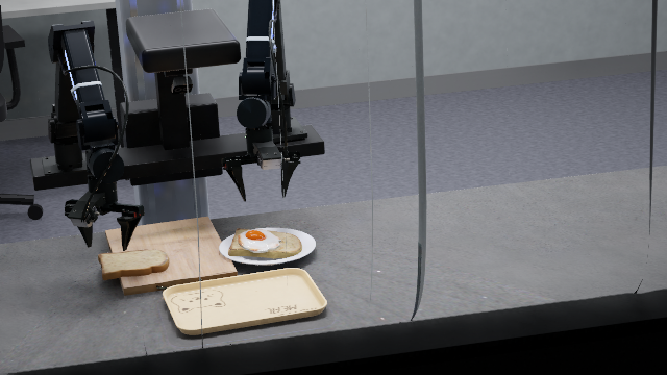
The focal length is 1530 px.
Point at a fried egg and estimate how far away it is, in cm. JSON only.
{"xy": [261, 245], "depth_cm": 317.1}
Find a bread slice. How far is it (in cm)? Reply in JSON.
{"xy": [233, 249], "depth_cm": 316.4}
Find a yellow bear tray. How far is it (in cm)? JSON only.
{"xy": [263, 296], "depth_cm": 301.6}
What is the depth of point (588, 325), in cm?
282.8
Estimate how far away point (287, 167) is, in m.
3.247
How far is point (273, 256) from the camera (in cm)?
315.9
